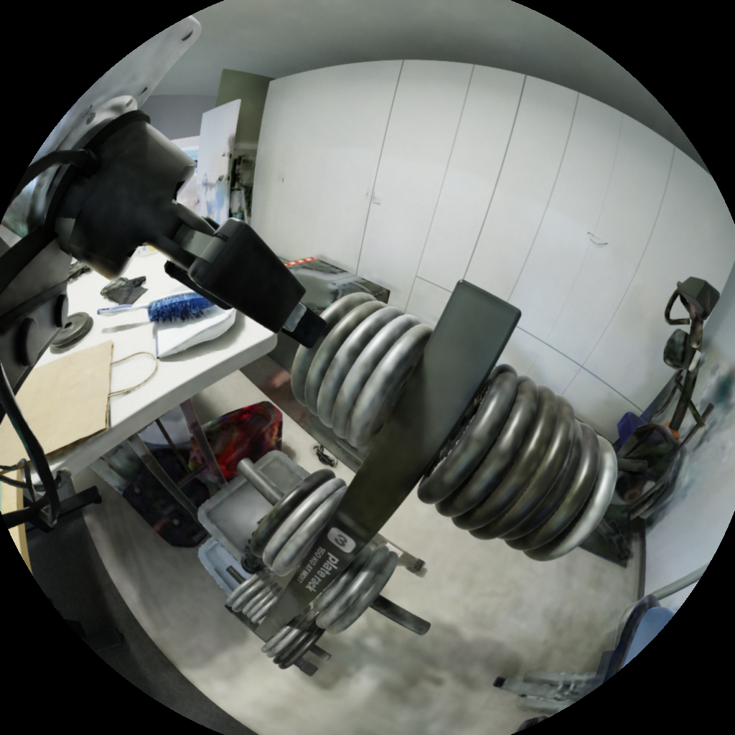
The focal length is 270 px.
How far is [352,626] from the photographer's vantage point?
0.699 meters

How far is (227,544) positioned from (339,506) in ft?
1.959

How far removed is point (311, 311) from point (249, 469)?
28.9 cm

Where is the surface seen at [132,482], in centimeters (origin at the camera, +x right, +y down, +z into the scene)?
(-86.7, 42.5, 67.1)

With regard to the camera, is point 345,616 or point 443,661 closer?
point 345,616

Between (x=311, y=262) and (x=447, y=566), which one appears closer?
(x=447, y=566)

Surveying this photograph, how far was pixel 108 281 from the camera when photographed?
57.2 centimetres

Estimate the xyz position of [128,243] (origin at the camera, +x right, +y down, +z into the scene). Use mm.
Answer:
(-98, -51, 72)

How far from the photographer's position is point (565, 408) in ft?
0.504

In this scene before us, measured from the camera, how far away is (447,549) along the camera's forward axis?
1.010m

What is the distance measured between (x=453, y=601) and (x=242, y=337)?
1.260 metres

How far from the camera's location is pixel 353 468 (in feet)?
4.133

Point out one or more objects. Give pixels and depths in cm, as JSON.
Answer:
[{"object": "weight rack", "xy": [396, 472], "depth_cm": 21.9}, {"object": "brown paper bag", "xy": [75, 401], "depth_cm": 26.4}, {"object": "barbell plate", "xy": [357, 607], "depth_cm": 23.2}, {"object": "black cloth glove", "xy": [127, 288], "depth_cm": 53.4}]

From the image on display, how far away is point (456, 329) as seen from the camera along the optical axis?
18.2 cm

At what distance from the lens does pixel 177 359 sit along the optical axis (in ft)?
1.352

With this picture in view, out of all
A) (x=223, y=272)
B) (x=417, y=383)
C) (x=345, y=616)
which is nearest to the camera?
(x=223, y=272)

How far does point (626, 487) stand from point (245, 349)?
171.9cm

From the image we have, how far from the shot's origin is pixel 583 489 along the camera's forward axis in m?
0.126
